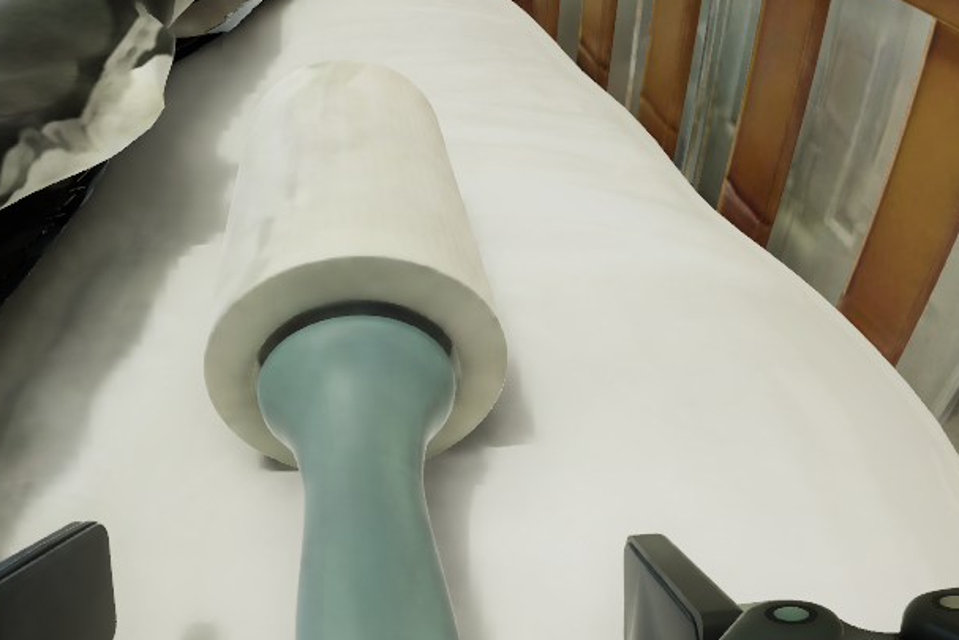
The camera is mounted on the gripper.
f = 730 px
In the wrist camera view, aligning the jaws with the surface at (618, 223) takes a move of 2.9 inches right and 3.0 inches up.
The off-center distance of the surface at (233, 174) from the gripper centerline is 2.5 inches left.
In the wrist camera view, aligning the jaws with the surface at (424, 214) takes a move of 0.4 inches right and 2.6 inches up.
The surface at (424, 214) lies ahead of the gripper tips, along the gripper axis, by 0.8 inches.
Looking down the gripper's axis, the fingertips are behind the surface at (618, 223) by 4.5 inches.
Along the tool axis, the surface at (233, 174) sits beyond the tool tip by 5.3 inches.
